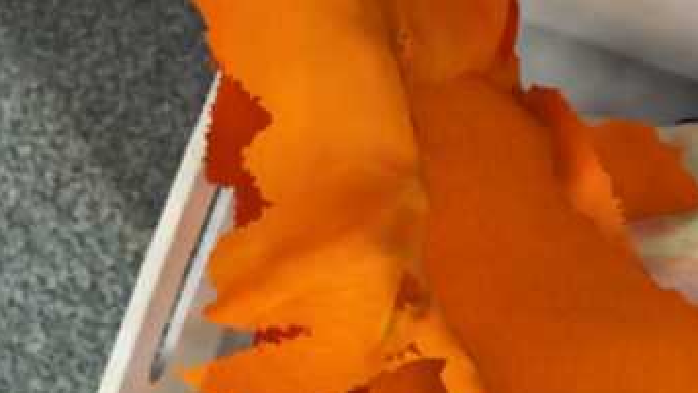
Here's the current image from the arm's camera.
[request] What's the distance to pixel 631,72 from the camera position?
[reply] Roughly 0.588m
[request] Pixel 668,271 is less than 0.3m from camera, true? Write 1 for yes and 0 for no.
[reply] 0
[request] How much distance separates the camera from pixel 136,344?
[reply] Roughly 0.448m
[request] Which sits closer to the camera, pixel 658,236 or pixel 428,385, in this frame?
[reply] Pixel 428,385
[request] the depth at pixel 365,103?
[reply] Roughly 0.331m
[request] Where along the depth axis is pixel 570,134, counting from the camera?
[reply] Roughly 0.407m
